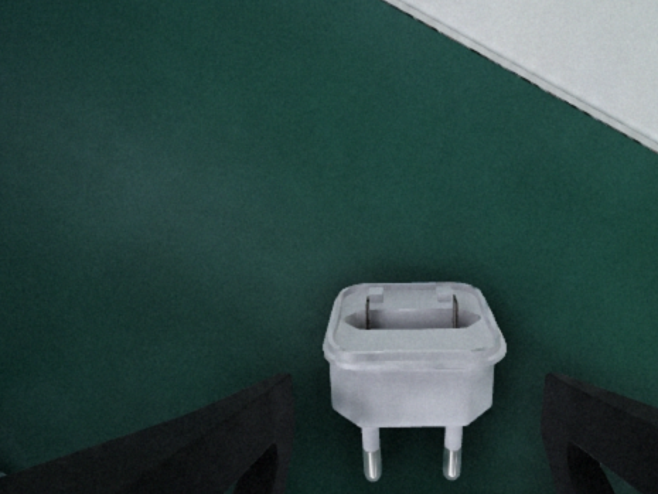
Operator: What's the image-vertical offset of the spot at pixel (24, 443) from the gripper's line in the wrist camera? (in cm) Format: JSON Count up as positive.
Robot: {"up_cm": -1.6}
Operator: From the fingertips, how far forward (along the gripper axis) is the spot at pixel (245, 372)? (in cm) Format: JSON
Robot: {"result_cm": 1.2}
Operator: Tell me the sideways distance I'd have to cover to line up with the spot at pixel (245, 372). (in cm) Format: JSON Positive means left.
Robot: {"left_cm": 4.0}
